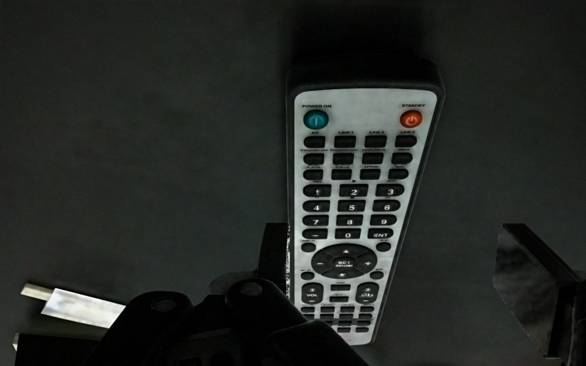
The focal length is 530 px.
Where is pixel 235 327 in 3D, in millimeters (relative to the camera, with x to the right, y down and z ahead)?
(-12, 31, 114)

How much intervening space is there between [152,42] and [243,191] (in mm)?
83

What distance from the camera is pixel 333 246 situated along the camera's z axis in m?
0.232

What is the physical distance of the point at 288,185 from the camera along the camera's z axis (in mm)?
201

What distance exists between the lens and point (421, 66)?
16.8cm

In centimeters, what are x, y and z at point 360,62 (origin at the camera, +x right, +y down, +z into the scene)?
(2.1, -3.8, 16.7)

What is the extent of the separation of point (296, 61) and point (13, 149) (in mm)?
122

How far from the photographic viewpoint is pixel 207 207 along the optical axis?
245mm

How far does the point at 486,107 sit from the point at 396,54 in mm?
45

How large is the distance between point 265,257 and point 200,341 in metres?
0.033

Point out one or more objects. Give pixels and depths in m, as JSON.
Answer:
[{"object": "remote control", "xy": [371, 140], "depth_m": 0.180}, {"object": "long white stick", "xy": [67, 301], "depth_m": 0.307}]

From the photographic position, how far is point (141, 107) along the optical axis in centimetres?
19.7

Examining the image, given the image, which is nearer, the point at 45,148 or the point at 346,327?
the point at 45,148

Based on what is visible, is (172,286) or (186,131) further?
(172,286)

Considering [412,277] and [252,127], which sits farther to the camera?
[412,277]

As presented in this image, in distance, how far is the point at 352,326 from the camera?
29.9 cm

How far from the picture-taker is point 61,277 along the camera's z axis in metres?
0.295

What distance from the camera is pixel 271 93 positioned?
0.192m
